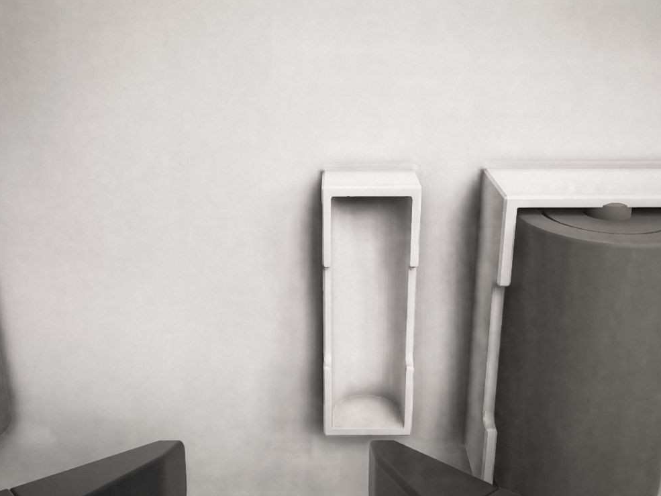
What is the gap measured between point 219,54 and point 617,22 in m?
0.075

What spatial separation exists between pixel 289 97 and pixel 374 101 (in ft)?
0.054

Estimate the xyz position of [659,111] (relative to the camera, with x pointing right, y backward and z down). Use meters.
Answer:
(0.064, -0.144, -0.027)

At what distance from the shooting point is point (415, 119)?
0.474 feet

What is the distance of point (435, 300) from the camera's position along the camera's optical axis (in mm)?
158

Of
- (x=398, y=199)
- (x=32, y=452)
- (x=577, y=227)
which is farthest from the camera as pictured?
(x=32, y=452)

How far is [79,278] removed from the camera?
0.157m

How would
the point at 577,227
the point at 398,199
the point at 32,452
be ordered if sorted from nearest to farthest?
the point at 577,227
the point at 398,199
the point at 32,452

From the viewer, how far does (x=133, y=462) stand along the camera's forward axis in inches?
3.84

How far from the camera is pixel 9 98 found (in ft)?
0.470

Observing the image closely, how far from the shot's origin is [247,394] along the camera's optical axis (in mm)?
167

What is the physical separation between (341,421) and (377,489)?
0.056m

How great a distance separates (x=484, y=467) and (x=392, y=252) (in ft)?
0.155

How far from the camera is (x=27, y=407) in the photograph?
0.168 metres

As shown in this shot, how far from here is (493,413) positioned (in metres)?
0.149

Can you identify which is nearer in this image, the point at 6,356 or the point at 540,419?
the point at 540,419

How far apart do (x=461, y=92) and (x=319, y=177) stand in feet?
0.106

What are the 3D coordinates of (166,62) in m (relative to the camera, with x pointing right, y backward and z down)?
(-0.031, -0.141, -0.036)

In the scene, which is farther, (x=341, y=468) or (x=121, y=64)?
(x=341, y=468)

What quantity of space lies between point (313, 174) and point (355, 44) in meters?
0.027

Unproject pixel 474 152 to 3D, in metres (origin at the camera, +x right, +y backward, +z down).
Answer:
(0.029, -0.147, -0.019)

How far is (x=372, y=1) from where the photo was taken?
0.449 ft

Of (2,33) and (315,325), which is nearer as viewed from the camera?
(2,33)
